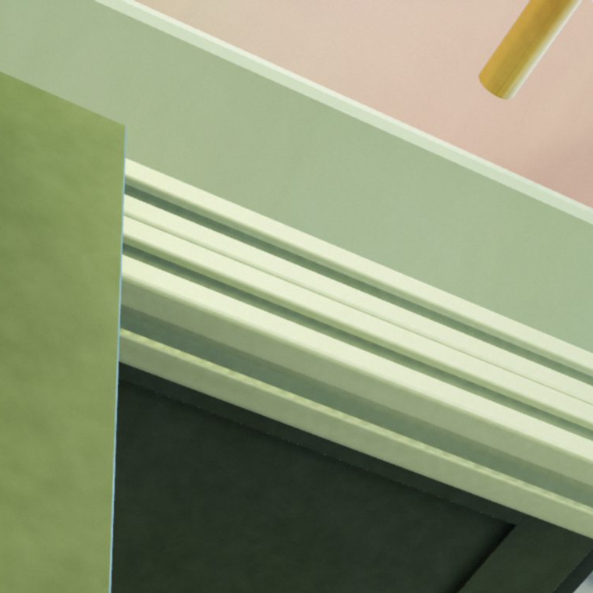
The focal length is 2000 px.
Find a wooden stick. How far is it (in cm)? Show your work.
Location: (513, 69)
Endpoints: (510, 28), (544, 52)
Span in the image = √((544 - 510)² + (52 - 28)²) = 42 px
True span ≈ 1.5 cm
Depth = focal length × true span / span in the image = 2000 × 1.5 / 42 = 71.4 cm
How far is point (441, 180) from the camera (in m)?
0.640
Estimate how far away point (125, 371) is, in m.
0.705
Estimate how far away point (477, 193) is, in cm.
64.5
